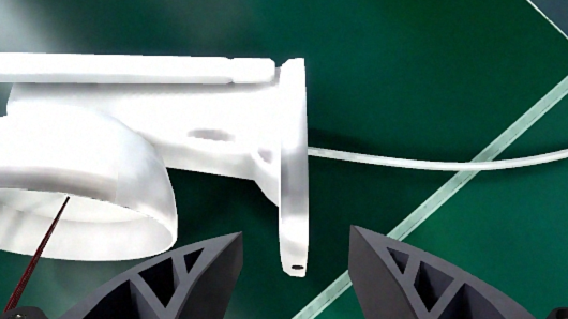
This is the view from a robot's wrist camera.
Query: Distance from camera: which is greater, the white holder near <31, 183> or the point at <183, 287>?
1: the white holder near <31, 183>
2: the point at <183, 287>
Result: 1: the white holder near <31, 183>
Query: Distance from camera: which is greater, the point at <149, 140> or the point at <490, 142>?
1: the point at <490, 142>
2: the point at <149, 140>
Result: 1: the point at <490, 142>
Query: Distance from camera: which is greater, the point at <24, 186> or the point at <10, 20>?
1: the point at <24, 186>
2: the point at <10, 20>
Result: 2: the point at <10, 20>
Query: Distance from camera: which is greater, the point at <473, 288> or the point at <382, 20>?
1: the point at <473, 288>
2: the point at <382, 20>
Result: 2: the point at <382, 20>
